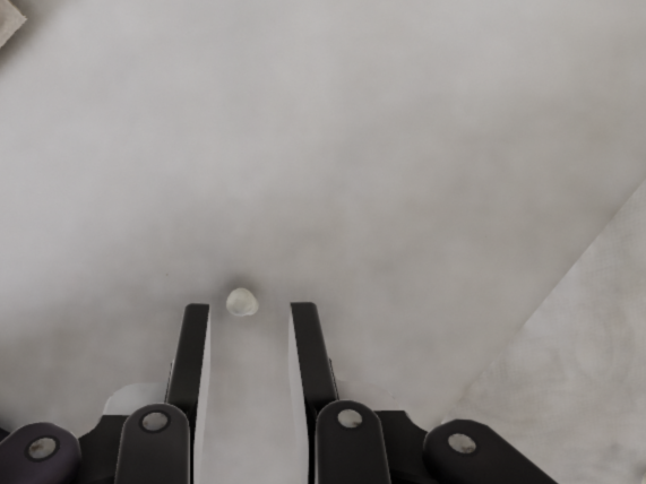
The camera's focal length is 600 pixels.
Query: depth from camera for the spot at pixel [321, 258]
[1] 172 millimeters [2] 374 millimeters
Result: [1] 172 millimeters
Query: Of the spot at pixel [565, 273] and the spot at pixel [498, 10], which sits deeper in the scene?
[1] the spot at pixel [498, 10] [2] the spot at pixel [565, 273]
Result: [2] the spot at pixel [565, 273]
Query: Would you say the spot at pixel [535, 118] sits under 300 millimeters away from the camera?
[1] Yes [2] No
Result: [1] Yes
Query: closer to camera: the spot at pixel [232, 156] or the spot at pixel [217, 431]?
[1] the spot at pixel [232, 156] [2] the spot at pixel [217, 431]
Result: [1] the spot at pixel [232, 156]
Query: Camera distance of the spot at pixel [600, 269]?
[1] 182 millimeters [2] 118 millimeters
Result: [1] 182 millimeters
